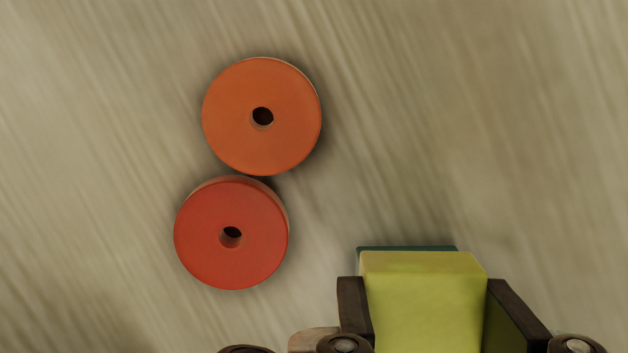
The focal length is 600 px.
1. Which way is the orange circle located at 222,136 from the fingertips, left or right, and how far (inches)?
2.2 to the left
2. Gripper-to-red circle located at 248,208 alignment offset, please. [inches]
1.9 to the left; 0.9 up
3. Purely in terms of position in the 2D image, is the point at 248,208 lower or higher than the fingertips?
higher
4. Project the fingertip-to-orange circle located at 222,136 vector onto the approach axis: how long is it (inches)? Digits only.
1.0
